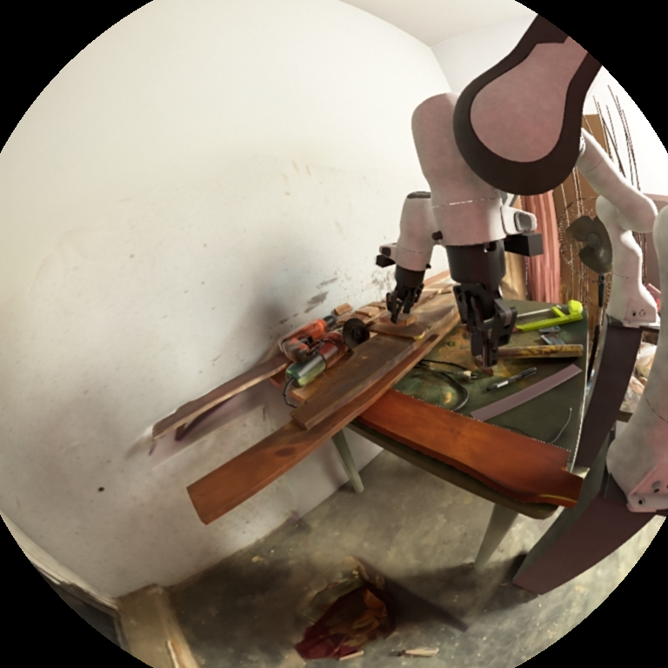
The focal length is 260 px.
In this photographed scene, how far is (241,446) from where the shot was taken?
0.779 meters

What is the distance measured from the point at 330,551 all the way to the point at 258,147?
149.6cm

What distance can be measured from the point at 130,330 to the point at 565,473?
37.46 inches

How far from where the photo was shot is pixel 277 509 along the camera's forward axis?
899mm

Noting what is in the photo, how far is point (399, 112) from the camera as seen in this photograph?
1.040m

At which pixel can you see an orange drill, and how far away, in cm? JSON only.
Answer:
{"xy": [293, 346], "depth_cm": 69.9}

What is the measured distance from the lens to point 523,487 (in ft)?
0.855

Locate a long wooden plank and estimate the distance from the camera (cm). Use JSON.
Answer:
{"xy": [254, 376], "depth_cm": 69.2}

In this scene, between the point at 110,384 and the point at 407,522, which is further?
the point at 407,522

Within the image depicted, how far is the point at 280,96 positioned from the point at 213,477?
115.6 cm

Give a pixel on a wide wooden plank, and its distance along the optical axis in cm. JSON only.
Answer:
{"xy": [336, 386], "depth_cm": 56.5}

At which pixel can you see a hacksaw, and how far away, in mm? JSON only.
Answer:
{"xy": [575, 304], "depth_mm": 607}

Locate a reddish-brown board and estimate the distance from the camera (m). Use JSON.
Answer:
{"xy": [485, 455], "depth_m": 0.332}

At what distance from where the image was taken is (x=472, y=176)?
0.210 meters

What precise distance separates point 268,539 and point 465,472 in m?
1.011

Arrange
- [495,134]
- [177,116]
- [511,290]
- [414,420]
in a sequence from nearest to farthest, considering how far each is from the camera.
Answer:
1. [495,134]
2. [414,420]
3. [177,116]
4. [511,290]

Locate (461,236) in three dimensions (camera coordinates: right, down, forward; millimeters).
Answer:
(137, -105, 245)

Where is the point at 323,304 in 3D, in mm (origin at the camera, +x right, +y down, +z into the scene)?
(-38, -102, 908)

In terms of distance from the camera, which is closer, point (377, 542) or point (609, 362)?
point (609, 362)

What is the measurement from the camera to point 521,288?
159.8 cm

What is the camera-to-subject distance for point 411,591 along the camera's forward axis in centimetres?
56.2

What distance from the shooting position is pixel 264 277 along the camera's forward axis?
0.763 metres
